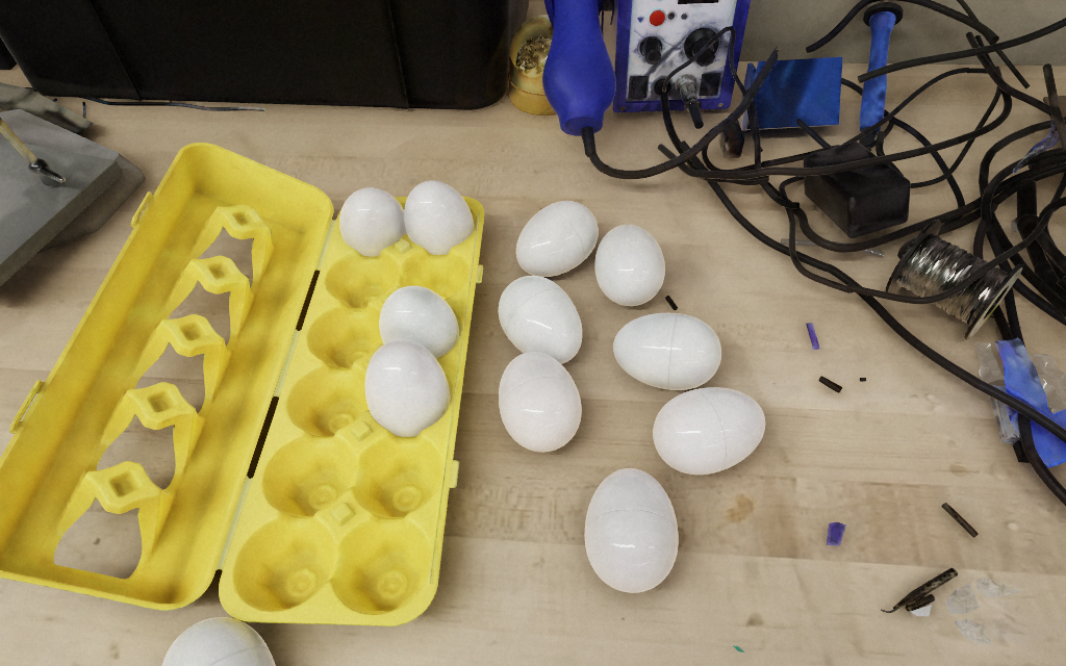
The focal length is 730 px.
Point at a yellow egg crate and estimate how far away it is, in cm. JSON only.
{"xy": [324, 457], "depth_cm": 39.8}
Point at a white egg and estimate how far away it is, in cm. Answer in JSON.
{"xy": [401, 406], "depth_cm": 37.8}
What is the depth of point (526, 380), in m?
0.39
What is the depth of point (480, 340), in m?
0.47
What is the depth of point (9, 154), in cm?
55.3
